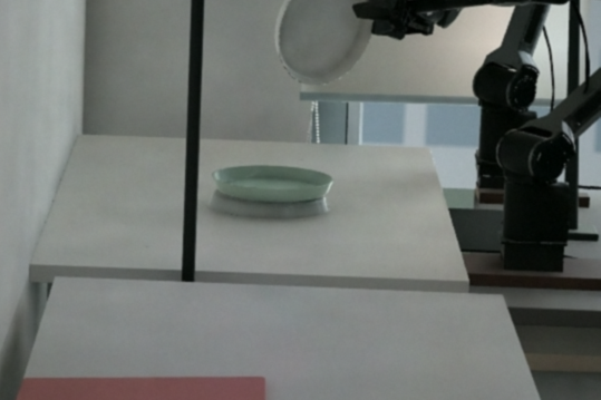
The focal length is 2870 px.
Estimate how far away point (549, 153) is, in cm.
406.4
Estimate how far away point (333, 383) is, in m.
3.361
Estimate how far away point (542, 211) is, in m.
4.089
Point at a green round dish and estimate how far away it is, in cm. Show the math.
Pixel: (306, 188)
Edges: (214, 180), (329, 186)
Size in pixels = sqrt((329 - 214)^2 + (186 - 180)^2) = 115 px
Physical size ≈ 17.4 cm
Depth = focal length * physical size / size in pixels = 2870 * 17.4 / 115 = 434.2 cm
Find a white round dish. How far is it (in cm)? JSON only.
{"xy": [304, 32], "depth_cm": 431.9}
